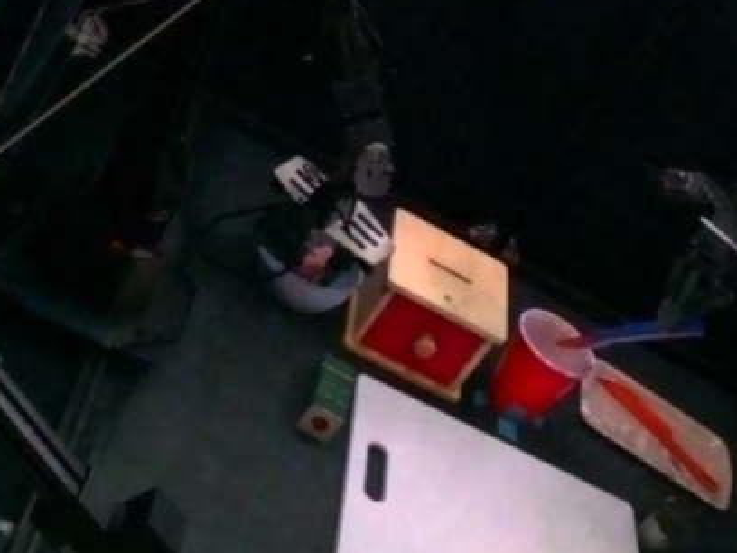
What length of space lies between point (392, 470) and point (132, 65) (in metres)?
0.626

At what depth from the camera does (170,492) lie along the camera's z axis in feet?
3.875

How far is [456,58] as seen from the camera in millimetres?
1629

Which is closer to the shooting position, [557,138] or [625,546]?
[625,546]

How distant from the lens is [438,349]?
146.8 cm

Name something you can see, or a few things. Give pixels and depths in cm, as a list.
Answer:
- wooden toy coin box (391, 311): 144.4 cm
- tray (649, 445): 164.7 cm
- red cup (522, 389): 148.9 cm
- blue handled utensil (600, 340): 143.5 cm
- green block (320, 425): 132.5 cm

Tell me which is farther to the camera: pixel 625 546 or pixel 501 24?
pixel 501 24

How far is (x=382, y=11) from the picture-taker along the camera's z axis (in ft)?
5.254

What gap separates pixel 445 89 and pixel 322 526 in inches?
24.96

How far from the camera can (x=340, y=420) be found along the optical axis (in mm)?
1318

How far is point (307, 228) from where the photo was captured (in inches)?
52.53

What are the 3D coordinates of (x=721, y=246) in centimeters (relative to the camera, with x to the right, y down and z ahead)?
(34.7, -2.9, 130.4)

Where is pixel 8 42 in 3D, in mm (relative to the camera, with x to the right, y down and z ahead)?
(-219, -142, 810)

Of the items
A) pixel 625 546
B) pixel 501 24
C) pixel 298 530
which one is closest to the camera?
pixel 298 530

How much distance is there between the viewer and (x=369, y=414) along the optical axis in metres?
1.396

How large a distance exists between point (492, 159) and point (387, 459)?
1.654ft

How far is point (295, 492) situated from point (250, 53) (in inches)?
24.38

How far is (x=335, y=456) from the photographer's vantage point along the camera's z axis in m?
1.331
